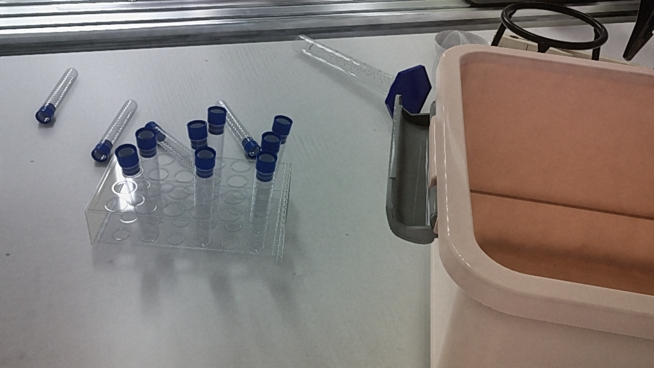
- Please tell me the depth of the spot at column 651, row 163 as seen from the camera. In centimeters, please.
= 40.9
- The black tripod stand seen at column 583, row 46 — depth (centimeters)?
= 45.3
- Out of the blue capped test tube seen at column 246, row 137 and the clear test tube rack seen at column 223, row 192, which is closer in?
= clear test tube rack
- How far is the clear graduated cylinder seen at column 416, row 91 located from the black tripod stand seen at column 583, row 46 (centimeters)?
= 16.5
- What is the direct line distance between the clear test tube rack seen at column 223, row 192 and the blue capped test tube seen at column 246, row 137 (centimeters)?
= 10.3
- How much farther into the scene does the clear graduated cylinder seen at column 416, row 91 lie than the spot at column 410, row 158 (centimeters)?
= 24.4
